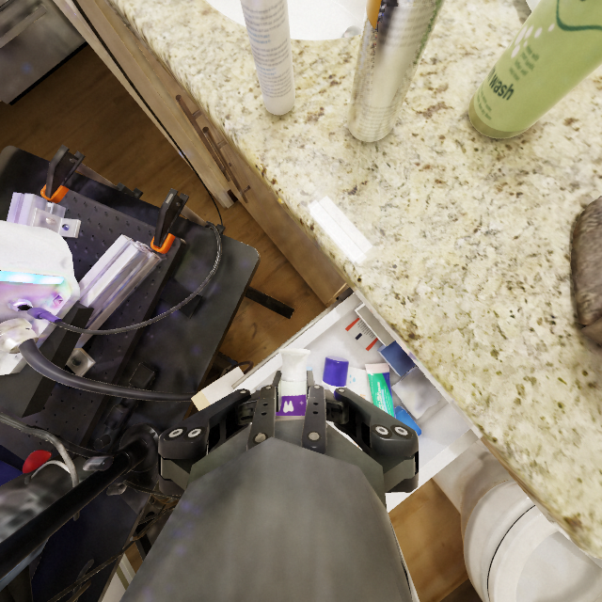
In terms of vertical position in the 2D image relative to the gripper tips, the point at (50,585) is further down.
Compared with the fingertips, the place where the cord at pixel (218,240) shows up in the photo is higher.
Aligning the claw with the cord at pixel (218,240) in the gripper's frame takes 13 cm left and 19 cm up.
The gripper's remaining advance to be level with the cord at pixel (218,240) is 11 cm.
